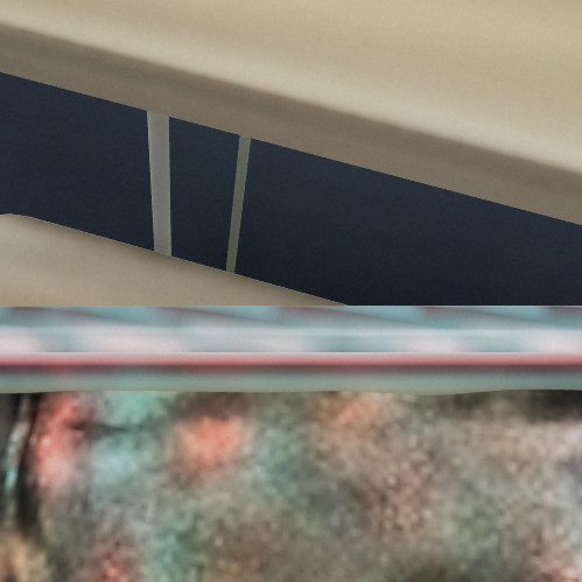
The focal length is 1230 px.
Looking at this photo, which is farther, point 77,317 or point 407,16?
point 407,16

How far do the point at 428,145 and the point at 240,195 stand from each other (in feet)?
0.484

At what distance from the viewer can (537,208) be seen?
0.325 feet

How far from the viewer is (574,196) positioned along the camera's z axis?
0.096 metres

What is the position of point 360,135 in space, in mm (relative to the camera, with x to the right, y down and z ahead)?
(5, -12, 95)

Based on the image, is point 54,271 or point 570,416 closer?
point 570,416

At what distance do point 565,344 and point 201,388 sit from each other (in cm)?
2.3

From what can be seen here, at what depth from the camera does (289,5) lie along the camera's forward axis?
94 mm

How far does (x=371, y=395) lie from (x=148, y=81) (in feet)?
0.103

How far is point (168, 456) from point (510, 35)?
4.2cm

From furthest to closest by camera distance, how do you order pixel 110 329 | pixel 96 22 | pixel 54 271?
pixel 54 271
pixel 96 22
pixel 110 329

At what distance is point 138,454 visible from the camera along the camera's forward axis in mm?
78

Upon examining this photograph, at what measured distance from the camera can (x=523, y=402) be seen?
3.16 inches

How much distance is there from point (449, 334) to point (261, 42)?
0.104 ft

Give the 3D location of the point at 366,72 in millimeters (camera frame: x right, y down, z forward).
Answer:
(6, -16, 92)

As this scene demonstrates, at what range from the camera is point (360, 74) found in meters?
0.092

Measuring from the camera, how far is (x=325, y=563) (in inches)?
3.02

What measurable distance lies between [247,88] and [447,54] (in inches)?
0.61

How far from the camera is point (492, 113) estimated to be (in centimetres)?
9.2

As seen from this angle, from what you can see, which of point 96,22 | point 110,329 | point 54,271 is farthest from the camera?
point 54,271

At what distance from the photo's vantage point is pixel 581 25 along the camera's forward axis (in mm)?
95

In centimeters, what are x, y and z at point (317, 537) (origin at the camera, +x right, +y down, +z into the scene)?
(0.2, 1.5, 7.7)
